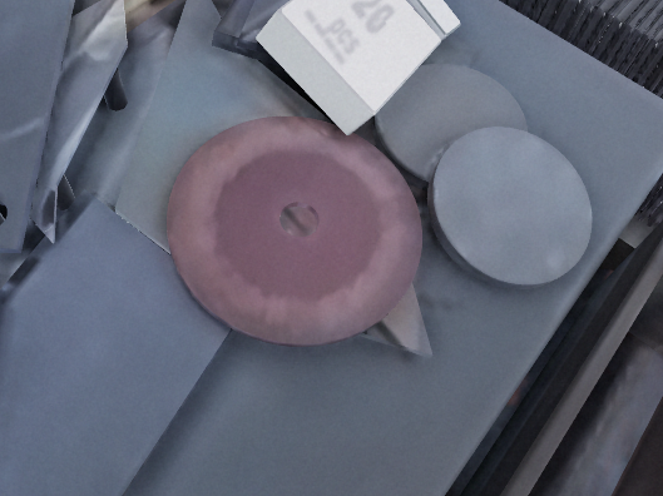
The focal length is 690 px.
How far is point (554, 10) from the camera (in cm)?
41.7
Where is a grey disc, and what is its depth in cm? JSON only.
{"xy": [500, 217], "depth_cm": 30.1}
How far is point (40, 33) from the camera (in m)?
0.29
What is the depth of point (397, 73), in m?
0.31
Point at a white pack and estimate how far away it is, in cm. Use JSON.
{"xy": [336, 58], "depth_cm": 29.4}
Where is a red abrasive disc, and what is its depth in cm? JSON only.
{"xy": [355, 272], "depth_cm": 28.1}
